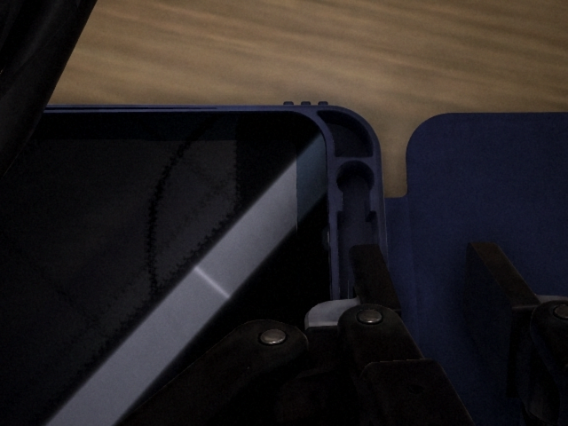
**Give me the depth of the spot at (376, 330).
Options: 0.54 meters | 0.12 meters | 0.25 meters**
0.12 meters

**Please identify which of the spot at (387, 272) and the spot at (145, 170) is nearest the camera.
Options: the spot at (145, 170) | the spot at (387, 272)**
the spot at (387, 272)

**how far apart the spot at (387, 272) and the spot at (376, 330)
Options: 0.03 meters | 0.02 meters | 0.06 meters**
0.03 meters

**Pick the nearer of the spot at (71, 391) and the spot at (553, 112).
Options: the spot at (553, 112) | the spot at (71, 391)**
the spot at (71, 391)

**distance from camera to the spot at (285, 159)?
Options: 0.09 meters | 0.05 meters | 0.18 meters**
0.18 meters

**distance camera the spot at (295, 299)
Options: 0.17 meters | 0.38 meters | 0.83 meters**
0.17 meters

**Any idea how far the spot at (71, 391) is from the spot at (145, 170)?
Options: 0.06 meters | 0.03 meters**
0.06 meters

